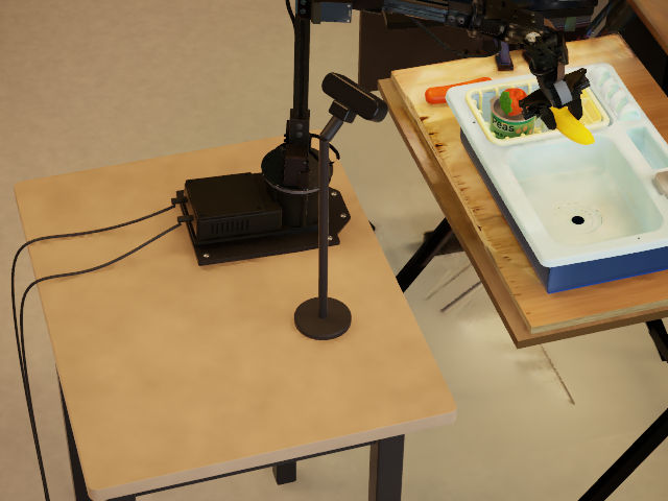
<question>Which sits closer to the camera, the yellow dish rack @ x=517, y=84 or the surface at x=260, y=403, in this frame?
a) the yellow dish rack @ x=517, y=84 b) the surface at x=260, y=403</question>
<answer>b</answer>
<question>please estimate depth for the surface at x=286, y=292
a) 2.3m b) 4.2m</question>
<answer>a</answer>
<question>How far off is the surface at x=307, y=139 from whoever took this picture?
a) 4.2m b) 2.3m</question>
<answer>b</answer>
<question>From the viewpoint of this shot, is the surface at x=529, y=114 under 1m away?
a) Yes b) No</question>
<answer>b</answer>
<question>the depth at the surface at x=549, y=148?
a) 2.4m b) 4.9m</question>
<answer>a</answer>
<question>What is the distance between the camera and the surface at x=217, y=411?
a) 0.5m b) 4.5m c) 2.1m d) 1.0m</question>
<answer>c</answer>
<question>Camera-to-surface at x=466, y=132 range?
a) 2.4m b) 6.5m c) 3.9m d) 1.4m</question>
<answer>a</answer>
